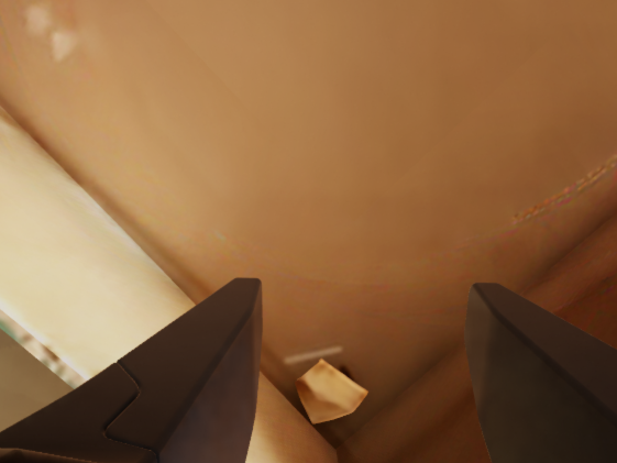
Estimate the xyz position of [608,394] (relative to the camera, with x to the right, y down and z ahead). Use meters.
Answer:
(0.030, 0.016, 0.070)

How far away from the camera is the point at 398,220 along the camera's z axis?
20.7cm

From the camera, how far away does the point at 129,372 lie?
73 millimetres

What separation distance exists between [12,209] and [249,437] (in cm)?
10.8

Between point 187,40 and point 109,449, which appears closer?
point 109,449

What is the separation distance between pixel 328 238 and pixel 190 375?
0.139 meters

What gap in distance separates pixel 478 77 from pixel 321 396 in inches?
4.09

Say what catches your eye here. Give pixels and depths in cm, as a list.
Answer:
- tan offcut [322,383]: 21.4 cm

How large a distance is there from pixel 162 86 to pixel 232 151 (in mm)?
27

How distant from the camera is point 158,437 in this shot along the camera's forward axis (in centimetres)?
6.1

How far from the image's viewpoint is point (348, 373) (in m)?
0.219

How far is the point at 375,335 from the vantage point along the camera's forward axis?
216mm

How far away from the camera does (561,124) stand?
0.198 meters

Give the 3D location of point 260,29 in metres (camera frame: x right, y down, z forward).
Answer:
(-0.013, -0.056, 0.198)

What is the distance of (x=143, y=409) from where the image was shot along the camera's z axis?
0.065 metres

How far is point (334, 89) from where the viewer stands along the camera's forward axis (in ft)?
0.656

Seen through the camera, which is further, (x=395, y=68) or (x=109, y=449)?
(x=395, y=68)
